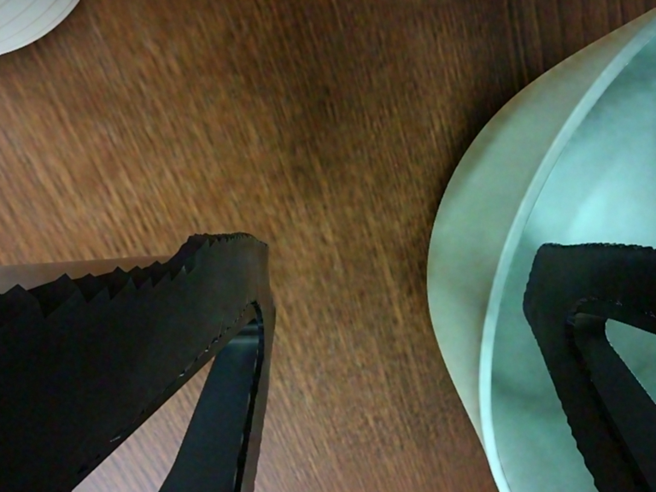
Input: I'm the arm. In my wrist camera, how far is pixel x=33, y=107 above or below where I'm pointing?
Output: Go 30 mm up.
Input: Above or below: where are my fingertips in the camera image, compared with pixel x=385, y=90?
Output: The fingertips appear below pixel x=385, y=90 in the camera image.
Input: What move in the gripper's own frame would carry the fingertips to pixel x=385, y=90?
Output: Approximately 0 mm to the left, 32 mm up and 32 mm forward.
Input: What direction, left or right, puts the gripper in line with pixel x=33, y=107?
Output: That's left.
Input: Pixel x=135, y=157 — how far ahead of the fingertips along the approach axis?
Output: I'd say 18 mm.
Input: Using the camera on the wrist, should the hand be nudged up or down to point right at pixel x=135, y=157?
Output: Should be up.
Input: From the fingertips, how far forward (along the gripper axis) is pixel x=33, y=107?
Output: About 16 mm along the axis.
